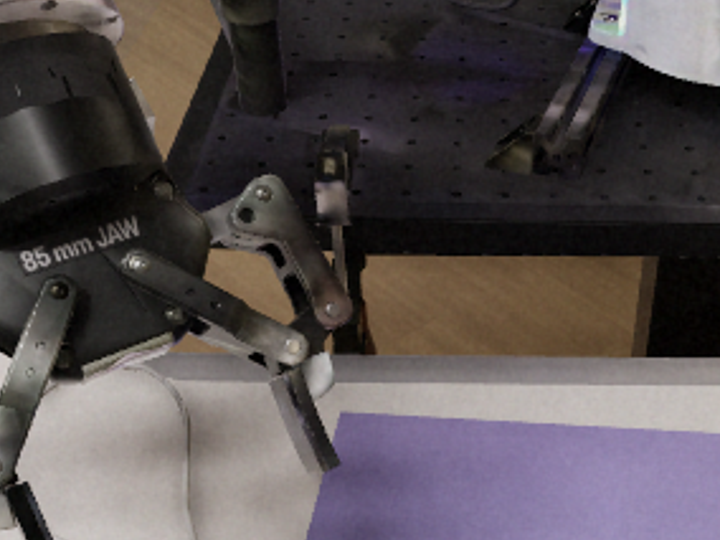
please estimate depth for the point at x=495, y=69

Close to 32.5 inches.

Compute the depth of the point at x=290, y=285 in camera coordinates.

Maybe 17.1 inches.

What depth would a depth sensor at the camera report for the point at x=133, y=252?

It's roughly 15.5 inches from the lens.

